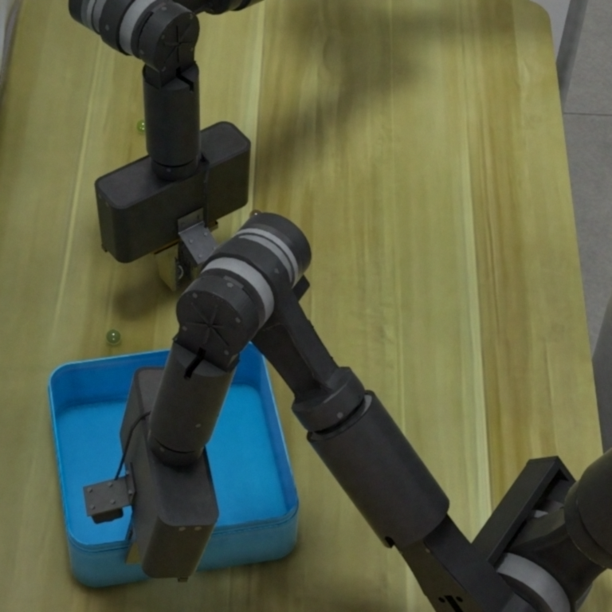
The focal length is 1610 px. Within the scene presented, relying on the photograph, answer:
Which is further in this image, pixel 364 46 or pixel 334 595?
pixel 364 46

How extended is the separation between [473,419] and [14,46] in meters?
0.68

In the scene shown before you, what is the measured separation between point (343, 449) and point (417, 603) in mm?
249

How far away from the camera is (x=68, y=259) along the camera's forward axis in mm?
1564

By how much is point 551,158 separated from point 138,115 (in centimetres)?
43.7

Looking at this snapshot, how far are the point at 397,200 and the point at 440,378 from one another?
0.758 feet

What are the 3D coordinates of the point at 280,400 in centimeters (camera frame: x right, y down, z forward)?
(-2.4, 8.6, 146.3)

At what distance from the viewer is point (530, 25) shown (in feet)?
5.99

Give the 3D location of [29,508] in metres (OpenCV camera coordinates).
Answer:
(-0.237, 0.173, 1.377)

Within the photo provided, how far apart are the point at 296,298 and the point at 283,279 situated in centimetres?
4.7

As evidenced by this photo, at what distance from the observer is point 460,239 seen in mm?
1604

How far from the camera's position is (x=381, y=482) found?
1149 millimetres

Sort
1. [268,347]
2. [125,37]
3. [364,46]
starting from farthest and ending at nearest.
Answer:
[364,46], [125,37], [268,347]

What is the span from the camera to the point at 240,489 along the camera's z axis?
139.6 centimetres

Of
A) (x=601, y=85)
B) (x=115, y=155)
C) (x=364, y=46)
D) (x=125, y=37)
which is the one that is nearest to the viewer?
(x=125, y=37)

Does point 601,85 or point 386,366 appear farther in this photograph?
point 601,85

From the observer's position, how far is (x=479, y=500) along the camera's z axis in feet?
4.60

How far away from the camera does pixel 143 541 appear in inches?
47.16

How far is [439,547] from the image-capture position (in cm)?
118.0

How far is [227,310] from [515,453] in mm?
450

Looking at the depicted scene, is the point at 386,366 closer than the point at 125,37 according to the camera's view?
No

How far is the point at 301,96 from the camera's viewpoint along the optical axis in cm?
173.1

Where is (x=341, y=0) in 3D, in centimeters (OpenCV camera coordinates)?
(4.1, -34.9, 184.1)
